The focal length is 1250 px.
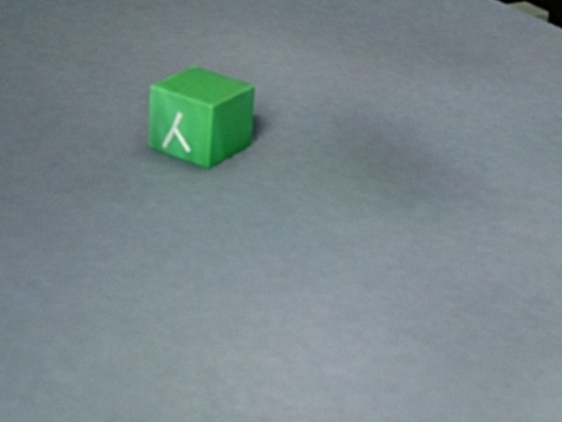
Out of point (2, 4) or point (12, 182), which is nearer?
point (12, 182)

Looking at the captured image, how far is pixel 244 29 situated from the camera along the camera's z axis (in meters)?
0.60

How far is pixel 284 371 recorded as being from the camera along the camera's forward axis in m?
0.35

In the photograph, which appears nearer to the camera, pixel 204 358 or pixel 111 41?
pixel 204 358

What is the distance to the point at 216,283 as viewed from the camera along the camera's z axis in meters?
0.39

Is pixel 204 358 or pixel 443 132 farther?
pixel 443 132

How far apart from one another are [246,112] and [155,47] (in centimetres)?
11.3

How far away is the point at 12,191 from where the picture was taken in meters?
0.44

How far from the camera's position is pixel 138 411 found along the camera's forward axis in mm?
333

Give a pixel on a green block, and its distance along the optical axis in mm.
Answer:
[206,138], 459 mm

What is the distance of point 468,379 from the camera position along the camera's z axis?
0.36 m

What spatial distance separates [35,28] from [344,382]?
0.977 ft

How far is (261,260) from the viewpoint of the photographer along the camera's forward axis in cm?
40.8

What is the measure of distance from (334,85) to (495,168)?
0.09 metres

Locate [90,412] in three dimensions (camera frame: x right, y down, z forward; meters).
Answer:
(-0.051, 0.054, 0.331)

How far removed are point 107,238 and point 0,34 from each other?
196 millimetres

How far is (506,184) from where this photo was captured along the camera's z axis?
0.47 m

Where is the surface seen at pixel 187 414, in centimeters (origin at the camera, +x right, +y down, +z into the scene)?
(-2.5, 5.5, 33.4)
